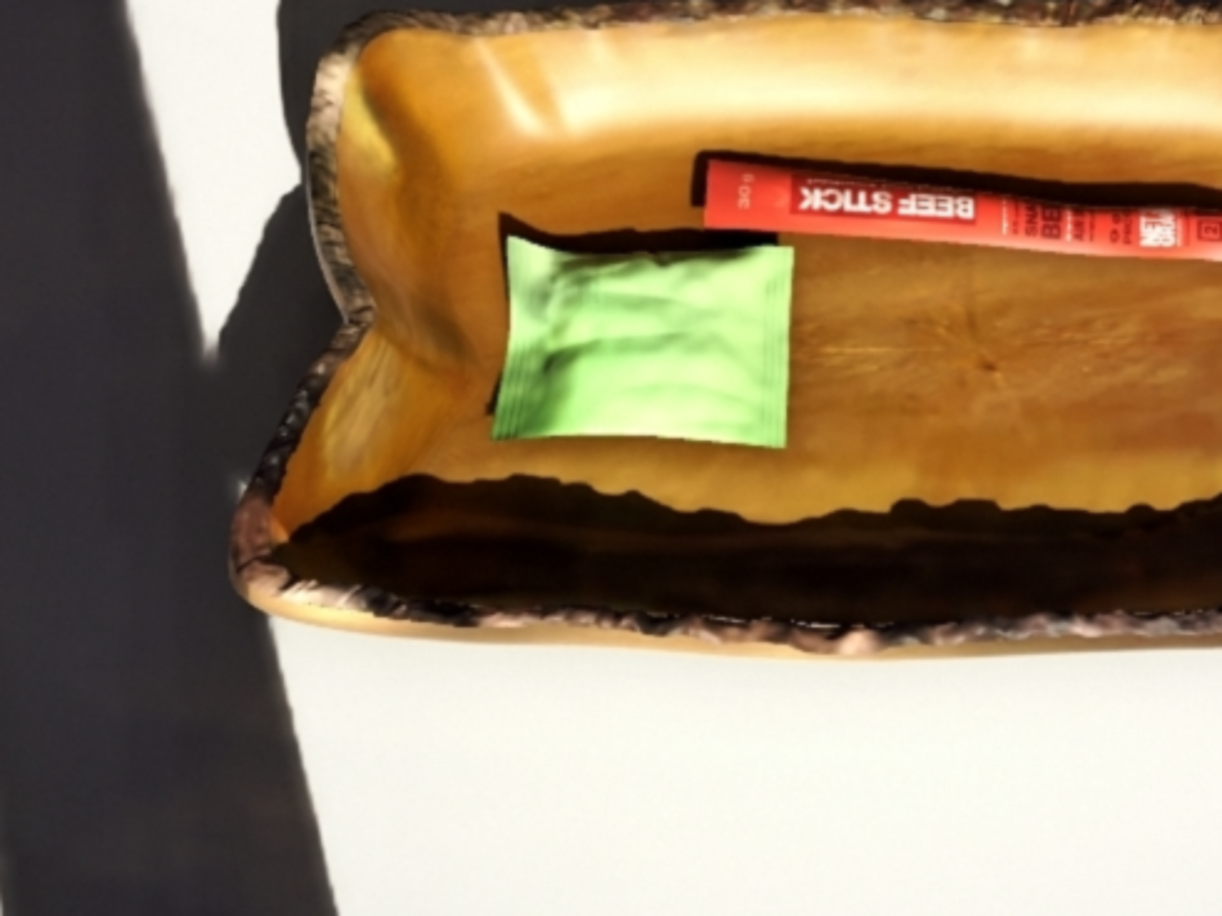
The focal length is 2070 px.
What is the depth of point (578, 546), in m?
0.70
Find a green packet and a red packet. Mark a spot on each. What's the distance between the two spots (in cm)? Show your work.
Green packet: pixel (638, 349), depth ≈ 71.2 cm
Red packet: pixel (1004, 215), depth ≈ 75.8 cm
Offset across the image ≈ 13.8 cm
Depth offset = 75.8 − 71.2 = 4.6 cm
Straight-line distance = √(offset across the image² + depth offset²) = √(13.8² + 4.6²) = 14.5 cm
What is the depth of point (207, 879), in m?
0.65
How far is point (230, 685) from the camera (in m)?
0.68
